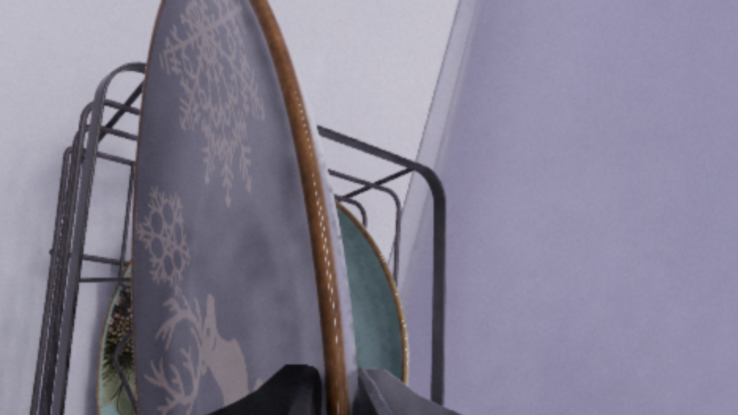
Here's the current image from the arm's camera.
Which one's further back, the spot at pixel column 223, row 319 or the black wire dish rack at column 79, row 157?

black wire dish rack at column 79, row 157

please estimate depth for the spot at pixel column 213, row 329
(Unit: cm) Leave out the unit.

23.3

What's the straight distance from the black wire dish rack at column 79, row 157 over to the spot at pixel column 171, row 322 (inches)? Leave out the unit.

4.6

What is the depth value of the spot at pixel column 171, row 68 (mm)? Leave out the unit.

235

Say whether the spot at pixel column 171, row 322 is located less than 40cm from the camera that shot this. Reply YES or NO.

YES

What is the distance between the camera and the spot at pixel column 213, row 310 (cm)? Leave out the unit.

23.2

